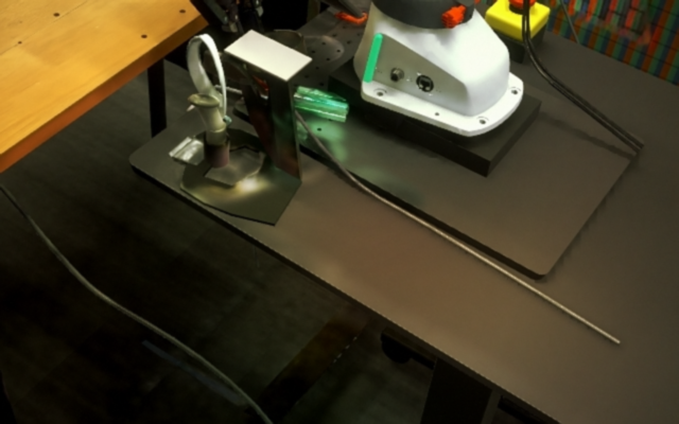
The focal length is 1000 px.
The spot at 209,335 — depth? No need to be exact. 209 cm
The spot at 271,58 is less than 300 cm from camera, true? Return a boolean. true
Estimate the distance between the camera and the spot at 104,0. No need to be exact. 143 cm
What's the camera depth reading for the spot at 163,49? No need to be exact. 138 cm
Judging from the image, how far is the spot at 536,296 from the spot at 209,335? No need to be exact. 110 cm
